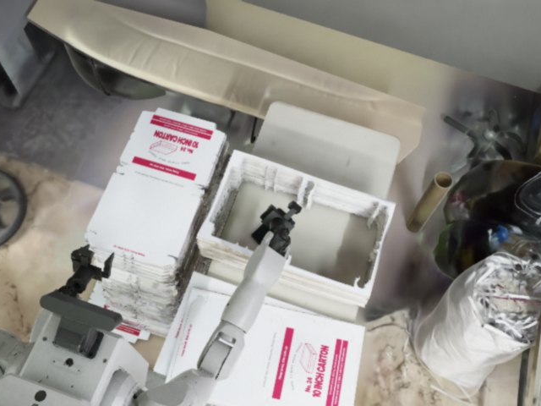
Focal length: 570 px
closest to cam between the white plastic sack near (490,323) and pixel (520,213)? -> The white plastic sack near (490,323)
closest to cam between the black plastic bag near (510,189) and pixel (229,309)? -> Pixel (229,309)
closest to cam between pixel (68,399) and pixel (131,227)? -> Pixel (68,399)
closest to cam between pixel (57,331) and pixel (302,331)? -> Pixel (57,331)
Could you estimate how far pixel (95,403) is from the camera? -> About 1.27 m
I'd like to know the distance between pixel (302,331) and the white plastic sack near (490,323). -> About 0.78 m
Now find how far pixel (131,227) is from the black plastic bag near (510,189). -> About 1.72 m
